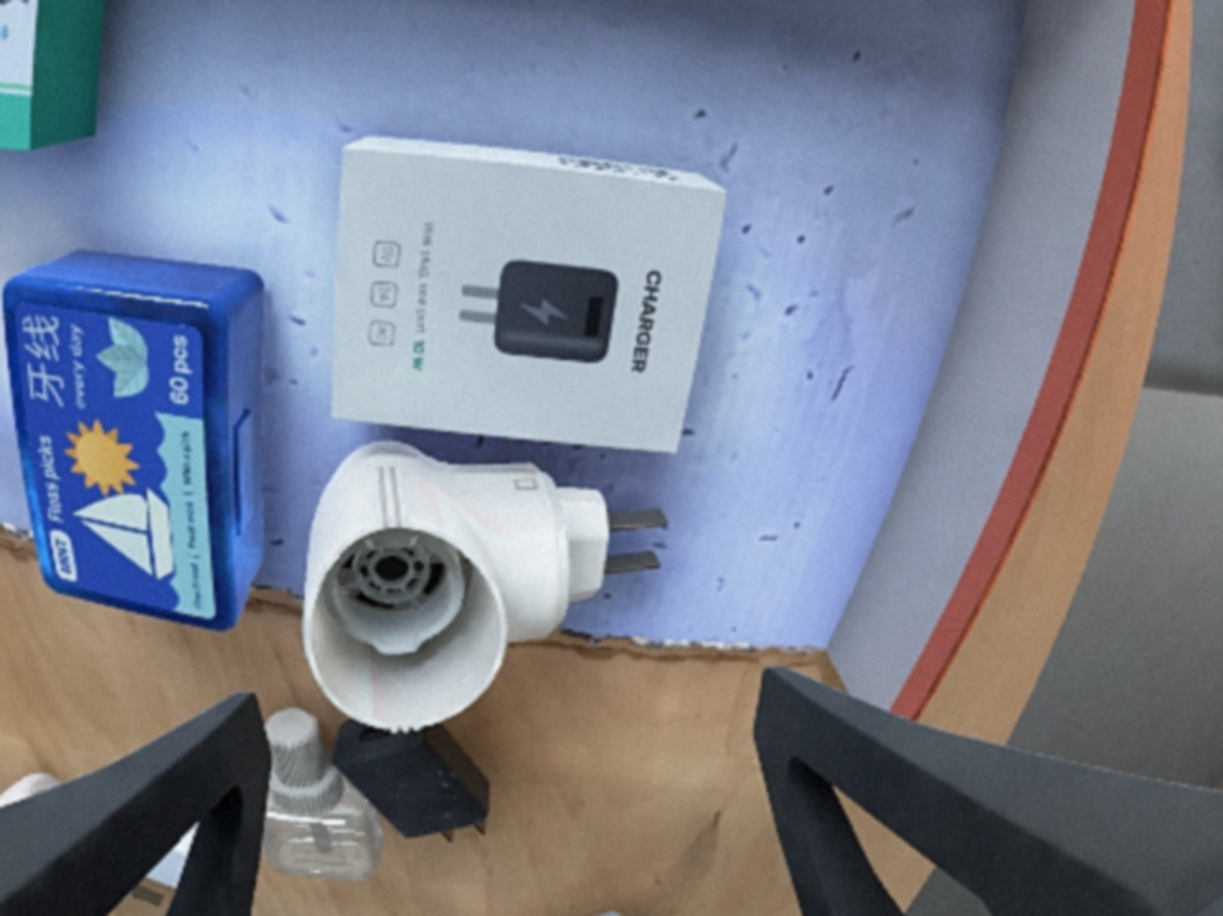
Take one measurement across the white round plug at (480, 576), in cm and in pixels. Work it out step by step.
Physical size ≈ 5.4 cm
Endpoints: (458, 712), (500, 464)
Size in the image = √((500 - 458)² + (712 - 464)²) = 252 px
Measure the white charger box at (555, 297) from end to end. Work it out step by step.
Physical size ≈ 7.2 cm
Endpoints: (335, 276), (704, 312)
Size in the image = √((704 - 335)² + (312 - 276)²) = 371 px
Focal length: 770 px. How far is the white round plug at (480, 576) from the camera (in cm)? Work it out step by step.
Distance = focal length × physical size / size in the image = 770 × 5.4 / 252 = 16.5 cm
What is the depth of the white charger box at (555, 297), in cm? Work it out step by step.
Distance = focal length × physical size / size in the image = 770 × 7.2 / 371 = 14.9 cm
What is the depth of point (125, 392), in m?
0.15
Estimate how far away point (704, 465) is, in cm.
18.8
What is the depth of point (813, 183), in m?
0.16
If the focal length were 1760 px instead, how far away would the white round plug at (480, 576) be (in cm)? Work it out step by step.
Distance = focal length × physical size / size in the image = 1760 × 5.4 / 252 = 37.7 cm
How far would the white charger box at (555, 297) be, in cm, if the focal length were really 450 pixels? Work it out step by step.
Distance = focal length × physical size / size in the image = 450 × 7.2 / 371 = 8.7 cm
